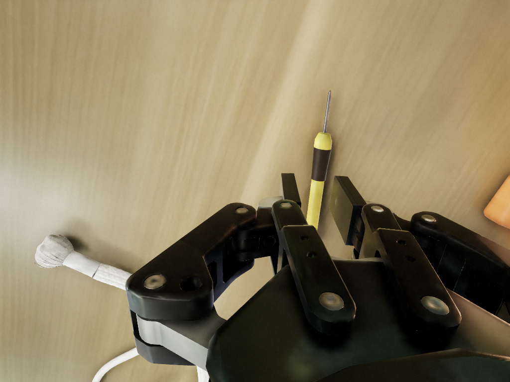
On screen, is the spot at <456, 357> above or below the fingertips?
In the photo, the spot at <456, 357> is below the fingertips.
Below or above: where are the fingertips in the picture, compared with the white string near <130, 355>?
The fingertips appear above the white string near <130, 355> in the picture.
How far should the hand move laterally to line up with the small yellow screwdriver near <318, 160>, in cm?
Should be 0.7cm right.
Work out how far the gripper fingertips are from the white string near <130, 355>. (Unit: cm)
Roughly 22.2cm.
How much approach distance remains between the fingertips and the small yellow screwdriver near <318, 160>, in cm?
It's 2.4cm.
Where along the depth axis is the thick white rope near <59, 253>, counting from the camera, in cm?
Roughly 20.9cm from the viewpoint.
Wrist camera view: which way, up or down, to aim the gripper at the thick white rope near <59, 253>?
Down, in its own frame.
